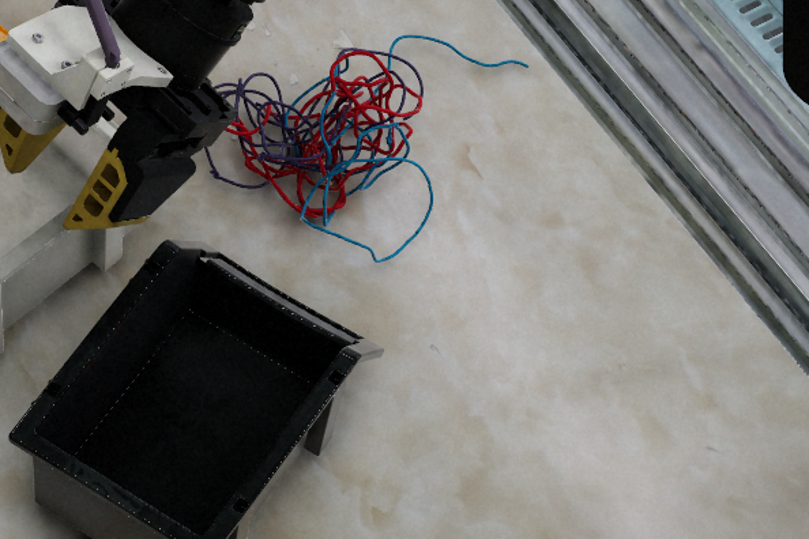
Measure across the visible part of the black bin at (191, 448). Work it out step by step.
True size ≈ 12.4 cm
Opposite edges: (85, 337), (281, 477)
Size in pixels = sqrt((281 - 85)^2 + (477 - 337)^2) = 241 px
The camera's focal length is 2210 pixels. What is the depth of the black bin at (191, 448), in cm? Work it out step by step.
Distance = focal length * true size / size in pixels = 2210 * 12.4 / 241 = 113.7 cm
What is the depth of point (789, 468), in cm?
121.4
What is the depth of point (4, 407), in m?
1.19
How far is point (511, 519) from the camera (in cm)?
118.1
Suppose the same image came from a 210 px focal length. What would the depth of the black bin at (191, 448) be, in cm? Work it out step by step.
Distance = focal length * true size / size in pixels = 210 * 12.4 / 241 = 10.8 cm
